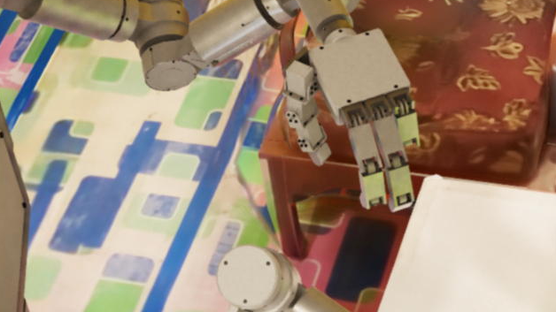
Could you figure out which of the spot at 359,128 and the spot at 181,59 is farther away?
spot at 181,59
How far do you reckon the spot at 25,239 is from the spot at 181,59, in cm?
36
How far away does the spot at 383,90 sit from the point where this was shot, in cm?
188
I want to know how far the spot at 25,239 is from the camera. (Unit: cm)
194
The spot at 301,108 to the spot at 383,90, how far, in cm?
11
Please give distance of the spot at 359,128 from the spot at 212,23. (Unit: cm)
34
how far away is the spot at 301,108 from the camera in this shot
(Unit: cm)
193
